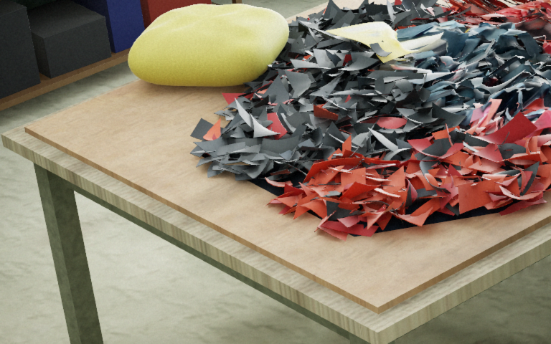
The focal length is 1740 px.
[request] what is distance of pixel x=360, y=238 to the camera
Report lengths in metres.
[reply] 4.0 meters
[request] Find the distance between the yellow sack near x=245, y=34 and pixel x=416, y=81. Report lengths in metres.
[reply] 0.5 meters
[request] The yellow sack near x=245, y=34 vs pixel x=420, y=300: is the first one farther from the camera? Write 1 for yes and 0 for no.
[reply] 1
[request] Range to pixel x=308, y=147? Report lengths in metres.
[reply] 4.2 meters
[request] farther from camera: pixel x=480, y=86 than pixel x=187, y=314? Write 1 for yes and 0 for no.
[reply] 0
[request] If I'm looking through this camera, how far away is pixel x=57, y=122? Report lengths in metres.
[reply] 4.8 meters
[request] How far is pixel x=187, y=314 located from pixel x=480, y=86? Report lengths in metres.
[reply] 1.3 meters
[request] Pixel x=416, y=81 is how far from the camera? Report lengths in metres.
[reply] 4.5 meters
